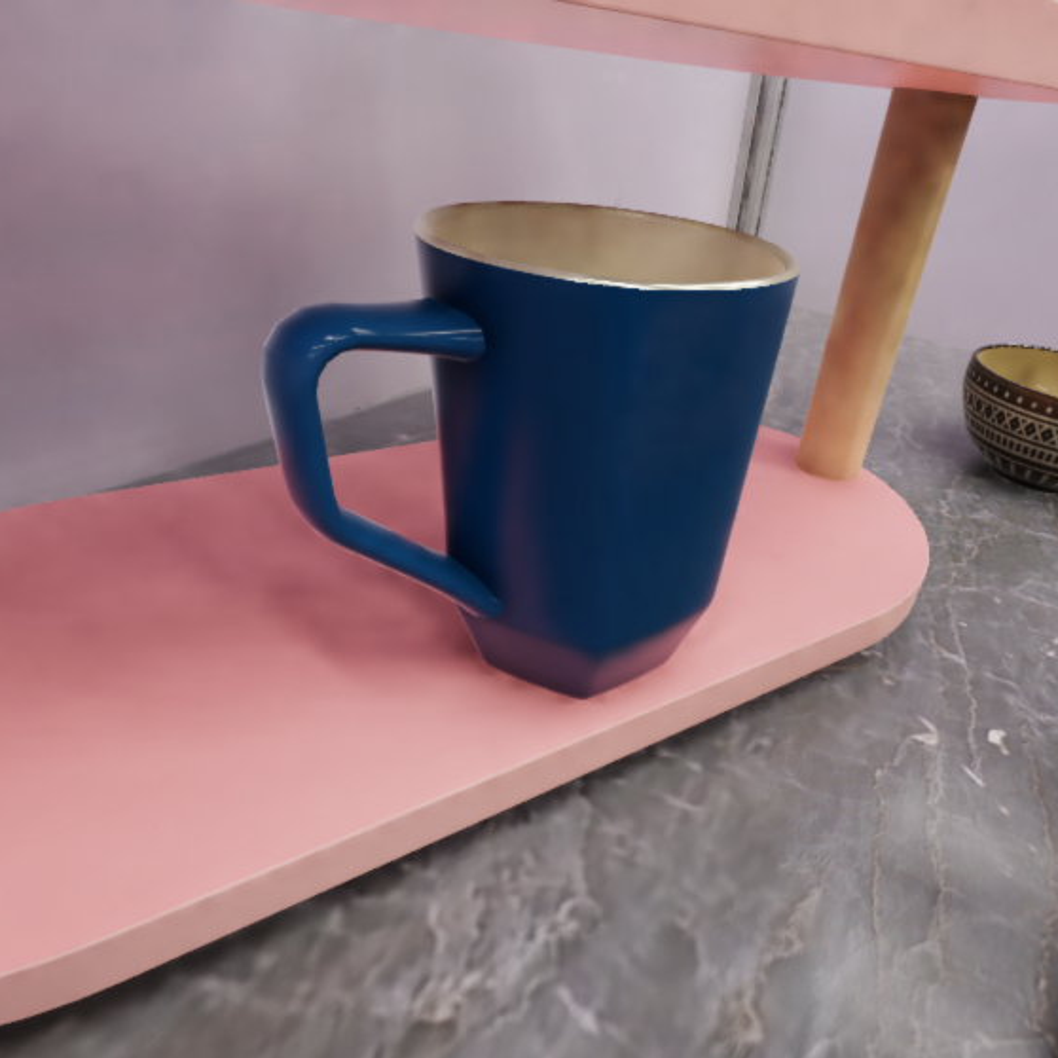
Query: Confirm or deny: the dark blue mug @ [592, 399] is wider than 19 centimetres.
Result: no
